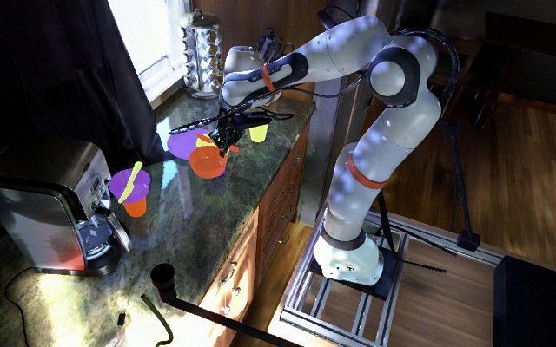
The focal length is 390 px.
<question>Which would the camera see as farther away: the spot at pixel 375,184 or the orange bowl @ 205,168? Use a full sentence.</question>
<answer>Checking the spot at pixel 375,184 against the orange bowl @ 205,168, the farther from the camera turns out to be the orange bowl @ 205,168.</answer>
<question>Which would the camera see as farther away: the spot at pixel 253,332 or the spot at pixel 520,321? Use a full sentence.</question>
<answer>Checking the spot at pixel 253,332 against the spot at pixel 520,321, the farther from the camera turns out to be the spot at pixel 520,321.</answer>
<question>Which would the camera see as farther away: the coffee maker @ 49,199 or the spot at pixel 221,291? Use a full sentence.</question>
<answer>Checking the coffee maker @ 49,199 against the spot at pixel 221,291, the farther from the camera turns out to be the spot at pixel 221,291.</answer>
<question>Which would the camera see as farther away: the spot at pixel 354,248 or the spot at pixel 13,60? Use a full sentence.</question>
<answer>Checking the spot at pixel 354,248 against the spot at pixel 13,60, the farther from the camera turns out to be the spot at pixel 354,248.</answer>
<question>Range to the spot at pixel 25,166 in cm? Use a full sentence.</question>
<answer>The photo places the spot at pixel 25,166 at a depth of 87.4 centimetres.</answer>
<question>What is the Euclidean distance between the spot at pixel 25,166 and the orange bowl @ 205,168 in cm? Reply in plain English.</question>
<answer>Straight-line distance, the spot at pixel 25,166 to the orange bowl @ 205,168: 49.6 centimetres.</answer>
